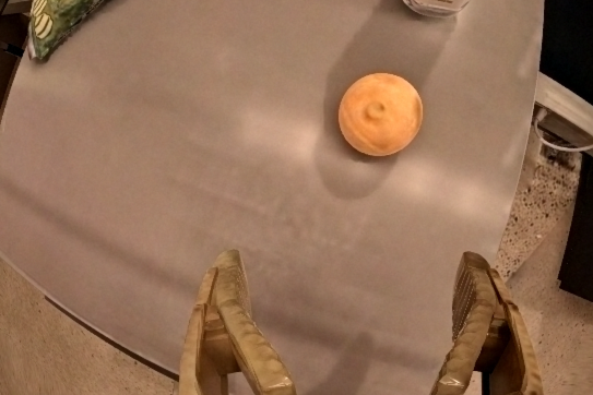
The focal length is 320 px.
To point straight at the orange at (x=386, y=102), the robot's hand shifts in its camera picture up.
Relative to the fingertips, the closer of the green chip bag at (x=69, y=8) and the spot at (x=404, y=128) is the spot at (x=404, y=128).
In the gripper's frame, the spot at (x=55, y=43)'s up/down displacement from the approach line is 16.5 cm up.
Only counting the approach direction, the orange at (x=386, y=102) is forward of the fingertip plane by 6.2 cm.
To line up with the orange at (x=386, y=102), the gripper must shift right.
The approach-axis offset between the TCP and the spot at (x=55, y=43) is 16.2 cm.
